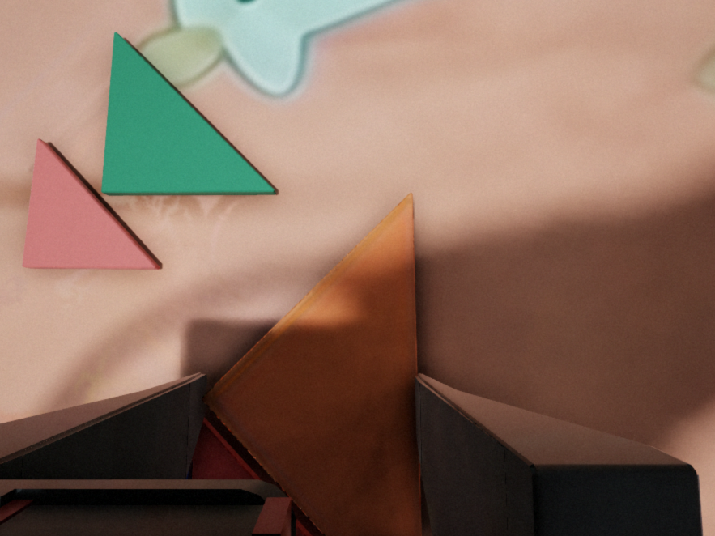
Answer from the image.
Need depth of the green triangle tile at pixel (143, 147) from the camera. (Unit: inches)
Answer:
5.7
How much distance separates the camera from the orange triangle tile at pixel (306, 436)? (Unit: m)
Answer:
0.123
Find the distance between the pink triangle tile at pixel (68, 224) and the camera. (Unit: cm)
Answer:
14.2
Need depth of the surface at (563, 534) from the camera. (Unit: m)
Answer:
0.053
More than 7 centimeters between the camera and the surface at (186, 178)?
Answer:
Yes
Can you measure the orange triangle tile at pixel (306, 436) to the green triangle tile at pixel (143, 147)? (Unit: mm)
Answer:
107
